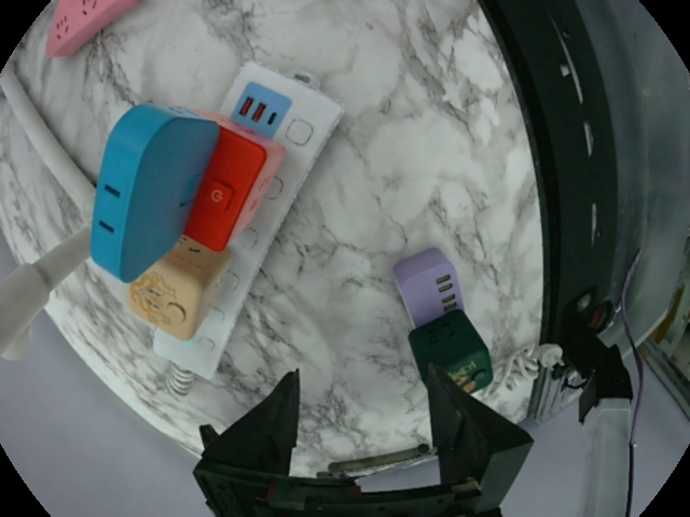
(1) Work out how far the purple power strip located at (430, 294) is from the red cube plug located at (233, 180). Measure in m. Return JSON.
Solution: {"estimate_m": 0.175}
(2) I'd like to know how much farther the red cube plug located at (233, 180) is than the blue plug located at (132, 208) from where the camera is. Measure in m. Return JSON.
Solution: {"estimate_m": 0.052}
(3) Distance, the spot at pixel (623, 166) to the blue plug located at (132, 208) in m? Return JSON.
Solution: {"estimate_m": 0.455}
